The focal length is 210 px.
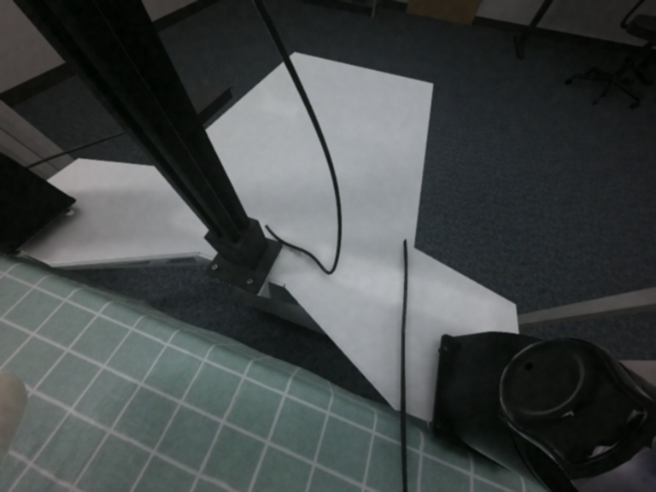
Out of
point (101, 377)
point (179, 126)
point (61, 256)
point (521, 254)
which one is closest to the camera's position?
point (179, 126)

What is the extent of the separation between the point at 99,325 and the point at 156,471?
0.162m

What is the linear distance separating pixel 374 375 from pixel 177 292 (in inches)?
42.72

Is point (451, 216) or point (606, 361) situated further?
point (451, 216)

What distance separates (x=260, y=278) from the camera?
0.264 m

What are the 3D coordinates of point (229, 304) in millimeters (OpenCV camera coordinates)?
(-462, 274, 978)

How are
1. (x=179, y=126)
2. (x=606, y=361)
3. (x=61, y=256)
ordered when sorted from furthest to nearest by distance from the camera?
(x=61, y=256) > (x=179, y=126) > (x=606, y=361)

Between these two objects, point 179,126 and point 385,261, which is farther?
point 385,261

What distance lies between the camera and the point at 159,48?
0.323 ft

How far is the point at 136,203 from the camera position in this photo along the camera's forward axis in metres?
0.320

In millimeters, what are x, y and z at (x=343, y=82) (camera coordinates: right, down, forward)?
(39, -406, 518)

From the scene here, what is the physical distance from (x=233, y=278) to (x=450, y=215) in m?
1.368

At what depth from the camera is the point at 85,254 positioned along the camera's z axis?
278mm

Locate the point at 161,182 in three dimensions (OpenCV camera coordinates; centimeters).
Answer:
(-27.2, -10.4, 34.2)

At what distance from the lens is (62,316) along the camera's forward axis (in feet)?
0.787

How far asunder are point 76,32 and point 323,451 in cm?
31.1

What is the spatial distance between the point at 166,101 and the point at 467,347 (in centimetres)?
30.2

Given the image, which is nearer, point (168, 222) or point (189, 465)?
point (189, 465)

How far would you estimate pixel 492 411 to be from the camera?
147 mm

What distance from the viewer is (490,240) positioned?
1218 mm

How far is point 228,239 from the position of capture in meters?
0.216

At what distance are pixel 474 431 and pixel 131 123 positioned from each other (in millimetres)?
313

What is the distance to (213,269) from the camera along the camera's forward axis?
0.863 feet
